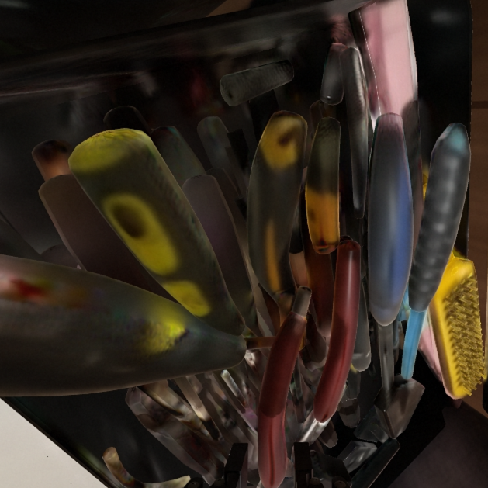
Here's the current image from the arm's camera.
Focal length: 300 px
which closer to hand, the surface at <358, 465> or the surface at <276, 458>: The surface at <276, 458>
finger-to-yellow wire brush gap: 6.2 in
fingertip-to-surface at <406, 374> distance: 4.4 in
